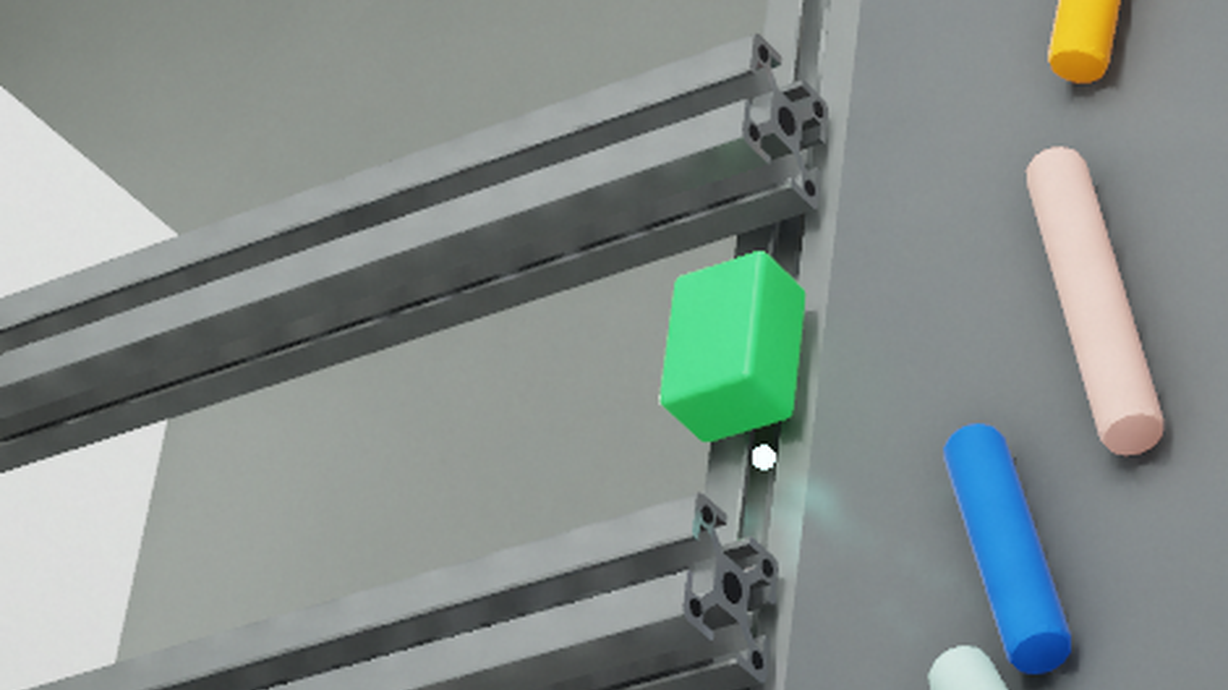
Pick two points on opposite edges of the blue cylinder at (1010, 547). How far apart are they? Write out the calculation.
Real size ≈ 1.3 cm
Edges: (975, 559), (1038, 538)
Size in the image = √((1038 − 975)² + (559 − 538)²) = 66 px
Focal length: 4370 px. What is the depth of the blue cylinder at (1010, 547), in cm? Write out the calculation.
Distance = focal length × real size ÷ size in the image = 4370 × 1.3 ÷ 66 = 86.1 cm
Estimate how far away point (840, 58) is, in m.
0.986
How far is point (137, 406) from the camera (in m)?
1.041
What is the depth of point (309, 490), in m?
2.243
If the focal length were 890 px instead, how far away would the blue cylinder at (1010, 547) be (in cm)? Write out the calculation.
Distance = focal length × real size ÷ size in the image = 890 × 1.3 ÷ 66 = 17.5 cm
